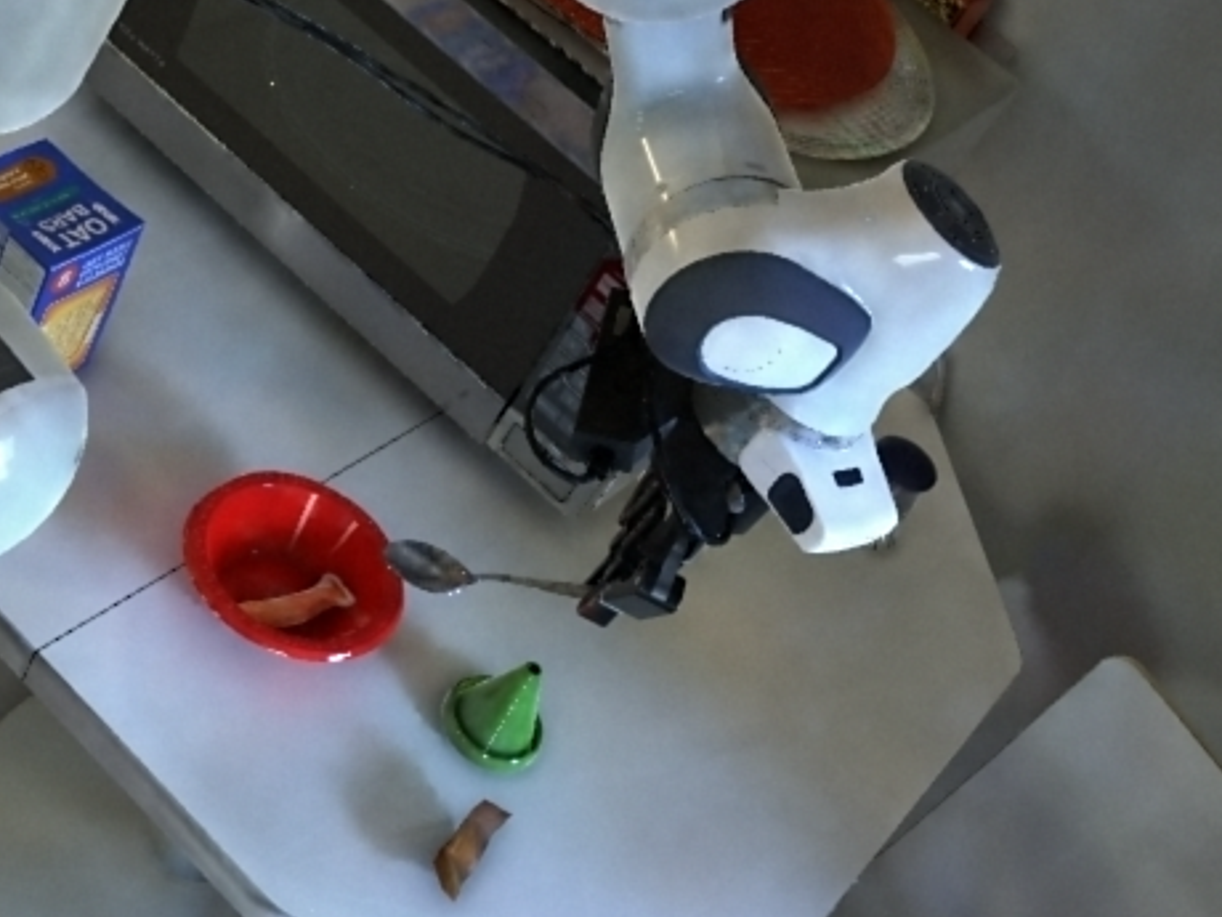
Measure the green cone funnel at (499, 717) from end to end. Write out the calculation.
Real size ≈ 6.3 cm
Edge pixels: (441, 717), (538, 717)
Apparent size = 538 − 441 = 97 px
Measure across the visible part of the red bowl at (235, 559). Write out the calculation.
Real size ≈ 15.0 cm
Edge pixels: (188, 513), (399, 619)
Apparent size = √((399 − 188)² + (619 − 513)²) = 236 px
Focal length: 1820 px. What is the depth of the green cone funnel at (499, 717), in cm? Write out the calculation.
Distance from the camera = focal length × real size / apparent size = 1820 × 6.3 / 97 = 118.2 cm
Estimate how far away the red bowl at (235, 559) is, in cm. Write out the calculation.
Distance from the camera = focal length × real size / apparent size = 1820 × 15.0 / 236 = 115.7 cm
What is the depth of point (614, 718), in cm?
124.9
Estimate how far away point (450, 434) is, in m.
1.379
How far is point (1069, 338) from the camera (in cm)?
157.1
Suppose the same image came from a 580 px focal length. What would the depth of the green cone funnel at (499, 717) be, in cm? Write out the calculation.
Distance from the camera = focal length × real size / apparent size = 580 × 6.3 / 97 = 37.7 cm
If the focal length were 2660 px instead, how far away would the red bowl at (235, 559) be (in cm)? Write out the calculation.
Distance from the camera = focal length × real size / apparent size = 2660 × 15.0 / 236 = 169.1 cm
